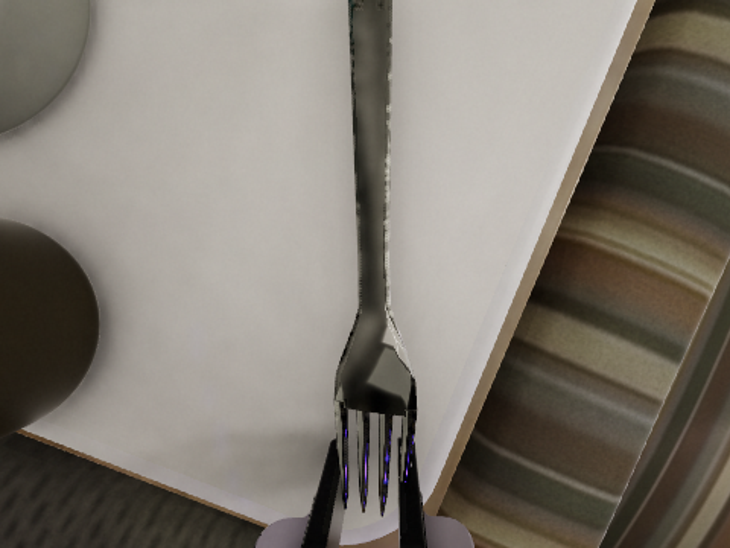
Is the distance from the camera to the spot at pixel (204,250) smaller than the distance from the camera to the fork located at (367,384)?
no
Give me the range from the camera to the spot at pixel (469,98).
Depth: 0.115 m.
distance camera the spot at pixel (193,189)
0.124 m.
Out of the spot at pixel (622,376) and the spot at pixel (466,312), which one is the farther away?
I think the spot at pixel (622,376).
